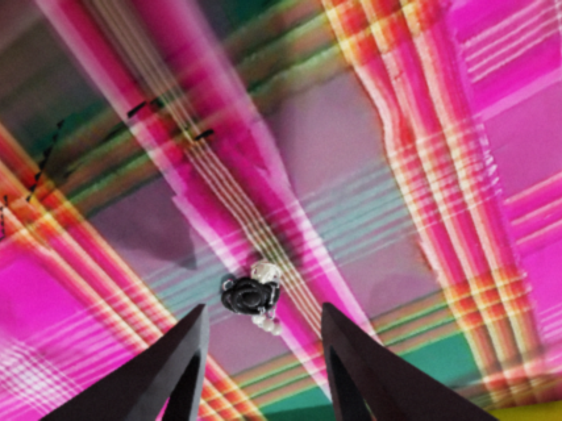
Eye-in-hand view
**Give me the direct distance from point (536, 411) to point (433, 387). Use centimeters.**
17.3

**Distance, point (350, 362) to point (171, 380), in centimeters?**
4.5

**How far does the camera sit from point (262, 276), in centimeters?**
11.9

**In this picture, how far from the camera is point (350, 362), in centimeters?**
7.5

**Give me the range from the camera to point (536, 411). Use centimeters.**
16.4

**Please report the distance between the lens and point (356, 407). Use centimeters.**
8.5

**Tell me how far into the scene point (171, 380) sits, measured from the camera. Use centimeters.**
6.7

